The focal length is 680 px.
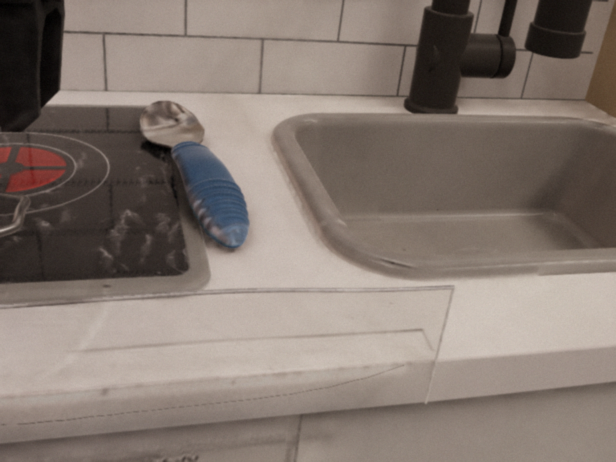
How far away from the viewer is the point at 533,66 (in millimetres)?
499

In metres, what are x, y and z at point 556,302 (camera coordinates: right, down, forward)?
(0.098, 0.028, 0.268)

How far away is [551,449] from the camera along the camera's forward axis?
0.283 m

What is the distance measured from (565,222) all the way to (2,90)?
394 millimetres

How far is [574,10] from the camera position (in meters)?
0.311

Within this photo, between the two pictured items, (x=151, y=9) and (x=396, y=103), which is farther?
(x=396, y=103)

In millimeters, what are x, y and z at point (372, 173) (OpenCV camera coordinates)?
(42, -37, 439)

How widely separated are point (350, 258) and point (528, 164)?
235mm

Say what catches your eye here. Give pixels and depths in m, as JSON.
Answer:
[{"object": "tap lever", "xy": [508, 61], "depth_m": 0.446}, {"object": "blue handled spoon", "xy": [231, 225], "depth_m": 0.275}]

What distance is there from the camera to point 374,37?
46.0 centimetres

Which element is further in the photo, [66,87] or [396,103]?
[396,103]

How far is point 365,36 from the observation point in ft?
1.502

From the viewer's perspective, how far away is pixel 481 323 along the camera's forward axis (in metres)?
0.251

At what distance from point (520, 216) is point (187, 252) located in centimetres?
29.0

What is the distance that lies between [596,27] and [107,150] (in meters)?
0.361

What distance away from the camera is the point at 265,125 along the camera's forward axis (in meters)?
0.409

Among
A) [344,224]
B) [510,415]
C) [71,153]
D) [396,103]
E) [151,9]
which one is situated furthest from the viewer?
[396,103]

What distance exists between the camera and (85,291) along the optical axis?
0.781 ft
